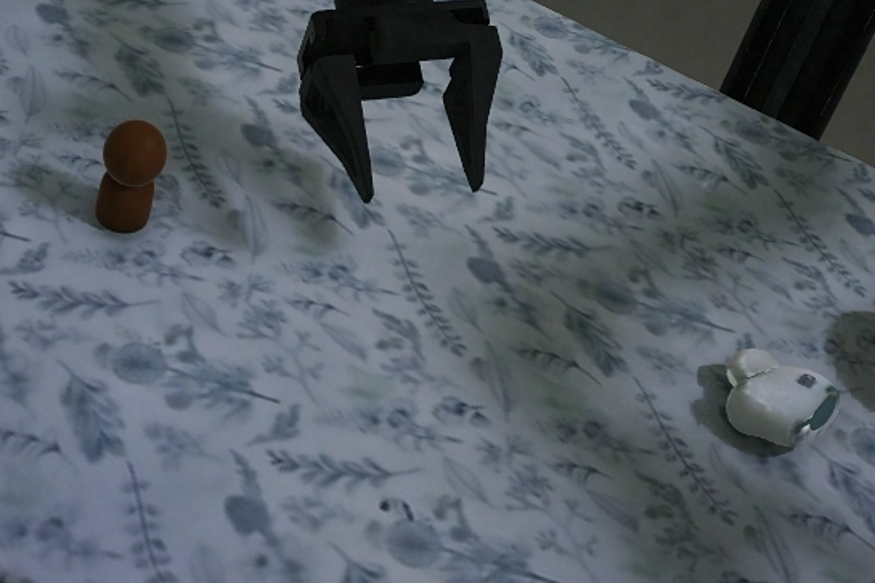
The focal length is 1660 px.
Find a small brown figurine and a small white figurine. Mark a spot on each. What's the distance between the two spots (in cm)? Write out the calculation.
Small brown figurine: pixel (126, 153), depth ≈ 91.1 cm
Small white figurine: pixel (765, 405), depth ≈ 91.7 cm
Gap across the image ≈ 37.9 cm
Depth gap = 91.7 - 91.1 = 0.6 cm
Straight-line distance = sqrt(gap across the image^2 + depth gap^2) = sqrt(37.9^2 + 0.6^2) = 37.9 cm
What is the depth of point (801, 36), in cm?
147.1
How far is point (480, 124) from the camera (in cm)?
92.0
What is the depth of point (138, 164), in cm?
91.2
